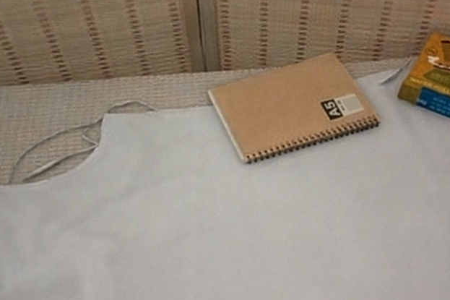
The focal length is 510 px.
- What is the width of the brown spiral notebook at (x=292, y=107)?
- roughly 21.2 centimetres
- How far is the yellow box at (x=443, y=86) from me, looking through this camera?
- I'd say 74.8 centimetres.
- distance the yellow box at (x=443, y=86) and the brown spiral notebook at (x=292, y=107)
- Around 22.2 centimetres, point to point.
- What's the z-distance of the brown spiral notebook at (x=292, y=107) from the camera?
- About 74.3 centimetres.
